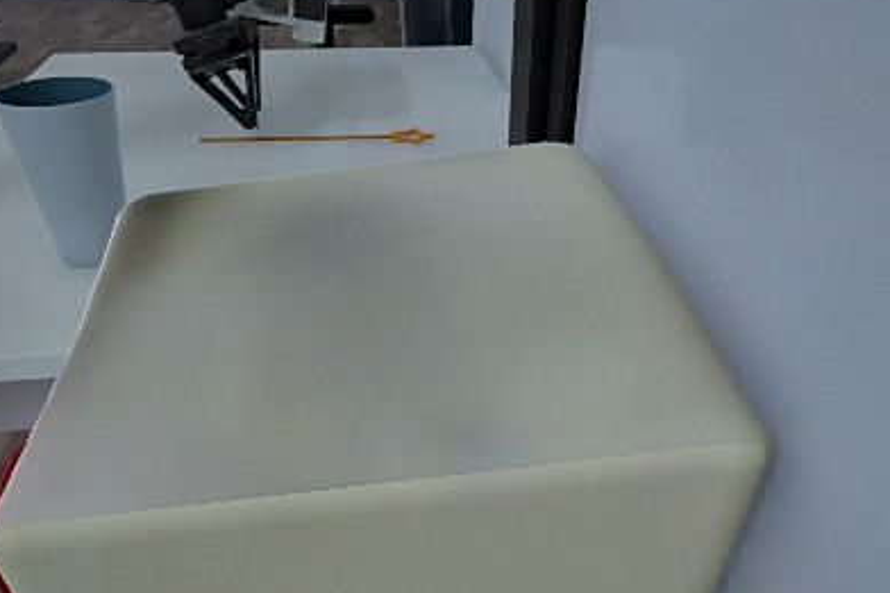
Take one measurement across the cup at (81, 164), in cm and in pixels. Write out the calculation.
Actual size: about 6.7 cm
Opposite edges: (29, 186), (120, 148)
Size in pixels = sqrt((120 - 29)^2 + (186 - 148)^2) = 99 px
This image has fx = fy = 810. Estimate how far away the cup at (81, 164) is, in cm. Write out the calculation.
Distance from the camera = focal length * actual size / size in pixels = 810 * 6.7 / 99 = 54.8 cm
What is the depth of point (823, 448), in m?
0.092
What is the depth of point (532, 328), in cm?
11.5
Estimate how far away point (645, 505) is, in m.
0.102
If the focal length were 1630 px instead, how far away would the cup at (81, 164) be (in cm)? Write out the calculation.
Distance from the camera = focal length * actual size / size in pixels = 1630 * 6.7 / 99 = 110.3 cm
